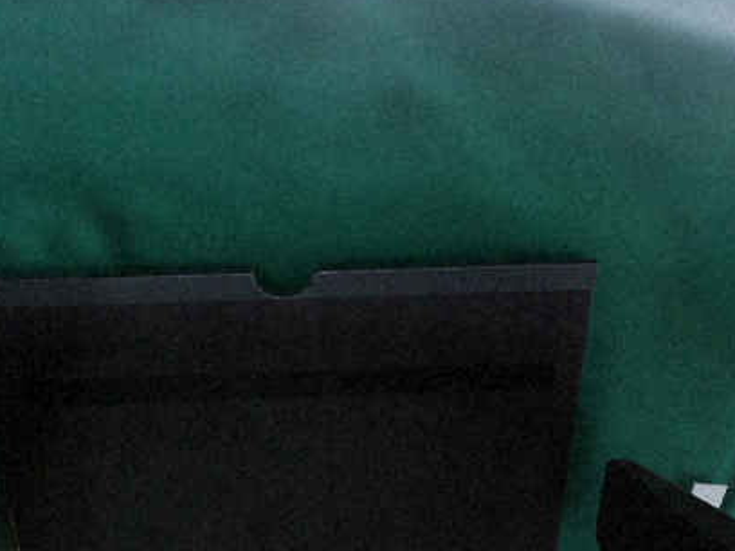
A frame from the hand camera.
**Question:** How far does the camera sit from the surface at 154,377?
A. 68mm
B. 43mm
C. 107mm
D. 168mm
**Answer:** C.

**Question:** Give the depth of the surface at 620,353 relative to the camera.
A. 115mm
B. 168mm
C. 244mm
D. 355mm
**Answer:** A.

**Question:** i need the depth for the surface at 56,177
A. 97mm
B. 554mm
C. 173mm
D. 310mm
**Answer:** A.

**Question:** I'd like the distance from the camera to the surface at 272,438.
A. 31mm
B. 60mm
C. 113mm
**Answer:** C.

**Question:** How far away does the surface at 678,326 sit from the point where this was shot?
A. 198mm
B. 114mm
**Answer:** B.

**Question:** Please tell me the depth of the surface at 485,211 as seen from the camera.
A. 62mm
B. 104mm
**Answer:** B.

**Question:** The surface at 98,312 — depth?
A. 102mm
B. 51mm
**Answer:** A.

